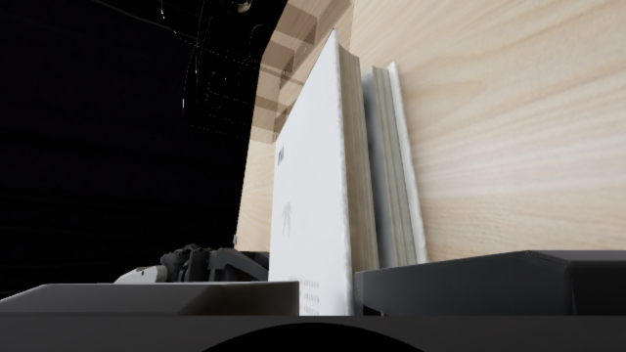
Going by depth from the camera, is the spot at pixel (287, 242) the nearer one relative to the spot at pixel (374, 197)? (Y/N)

N

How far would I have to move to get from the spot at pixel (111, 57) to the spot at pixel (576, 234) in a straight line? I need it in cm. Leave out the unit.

178.8

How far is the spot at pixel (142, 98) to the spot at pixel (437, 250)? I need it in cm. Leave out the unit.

165.7

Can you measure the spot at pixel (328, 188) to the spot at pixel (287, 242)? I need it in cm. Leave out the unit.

7.3

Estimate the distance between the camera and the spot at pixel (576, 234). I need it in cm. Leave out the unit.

7.3

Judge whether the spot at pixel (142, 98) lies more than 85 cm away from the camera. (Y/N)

Y

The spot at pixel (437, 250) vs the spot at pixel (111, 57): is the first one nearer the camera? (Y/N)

Y

